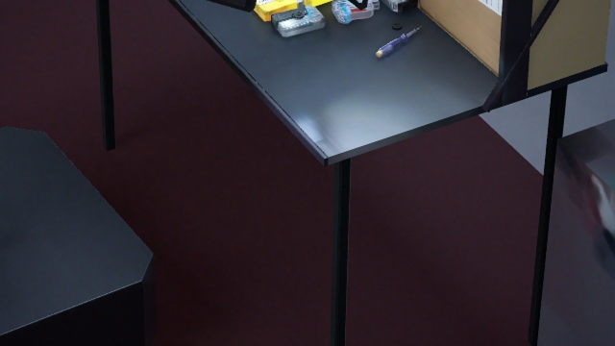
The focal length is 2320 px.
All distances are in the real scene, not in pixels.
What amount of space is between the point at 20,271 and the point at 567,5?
1.231 meters

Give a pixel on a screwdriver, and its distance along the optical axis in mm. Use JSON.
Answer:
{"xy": [396, 43], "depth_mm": 4402}

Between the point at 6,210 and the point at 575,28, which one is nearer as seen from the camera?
the point at 575,28

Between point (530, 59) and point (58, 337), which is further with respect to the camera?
point (58, 337)

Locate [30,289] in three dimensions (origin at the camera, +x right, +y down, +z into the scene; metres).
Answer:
(-0.549, 0.231, 4.600)

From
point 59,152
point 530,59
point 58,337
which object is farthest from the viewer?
point 59,152

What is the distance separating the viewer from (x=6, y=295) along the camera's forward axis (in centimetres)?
458.5

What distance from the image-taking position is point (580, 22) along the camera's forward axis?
4.283m

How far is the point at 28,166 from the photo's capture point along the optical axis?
491.6 centimetres

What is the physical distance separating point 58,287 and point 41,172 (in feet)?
1.244

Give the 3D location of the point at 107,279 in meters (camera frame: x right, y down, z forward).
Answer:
(-0.399, 0.212, 4.629)

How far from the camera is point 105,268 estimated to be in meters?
4.654

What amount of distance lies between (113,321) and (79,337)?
0.079m

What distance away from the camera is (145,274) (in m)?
4.645

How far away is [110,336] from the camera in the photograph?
15.300ft

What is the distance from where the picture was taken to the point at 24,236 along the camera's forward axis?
4.730m

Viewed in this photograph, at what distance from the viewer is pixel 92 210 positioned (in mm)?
4800

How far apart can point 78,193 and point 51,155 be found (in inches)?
5.82
